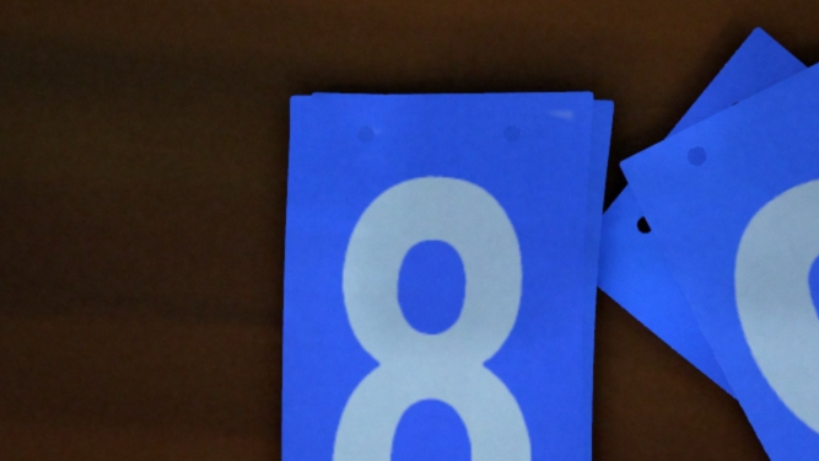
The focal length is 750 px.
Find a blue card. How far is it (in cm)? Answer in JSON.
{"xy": [443, 370], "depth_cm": 19.4}
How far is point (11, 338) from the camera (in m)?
0.200
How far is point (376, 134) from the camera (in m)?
0.197
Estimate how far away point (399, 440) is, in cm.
19.3
